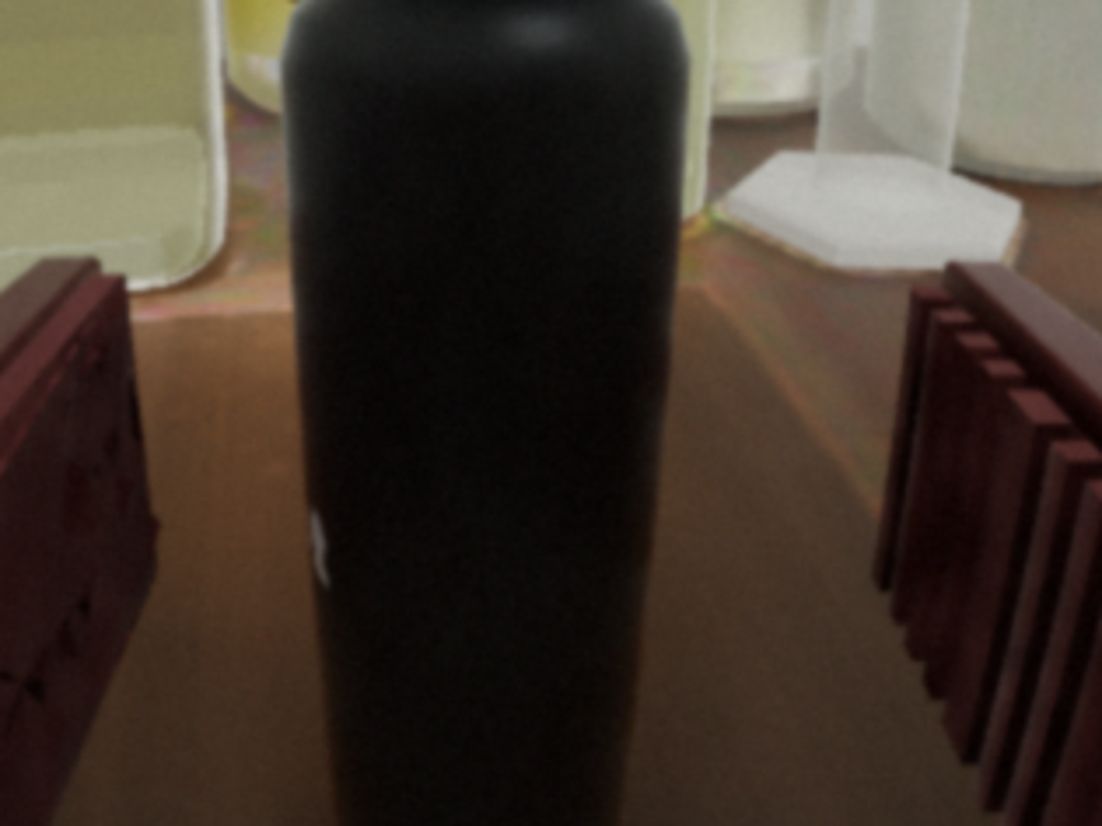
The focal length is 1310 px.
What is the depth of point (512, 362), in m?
0.068
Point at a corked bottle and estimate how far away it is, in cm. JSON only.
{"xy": [19, 71], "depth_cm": 20.0}
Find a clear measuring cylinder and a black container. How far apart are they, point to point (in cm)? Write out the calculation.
Clear measuring cylinder: at (886, 71), depth ~ 23.0 cm
Black container: at (544, 89), depth ~ 6.2 cm
Gap across the image ~ 9.0 cm
Depth gap = 23.0 - 6.2 = 16.8 cm
Total distance = sqrt(gap across the image**2 + depth gap**2) = sqrt(9.0**2 + 16.8**2) = 19.1 cm
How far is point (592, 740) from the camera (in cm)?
8.4
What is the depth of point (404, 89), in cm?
6.2
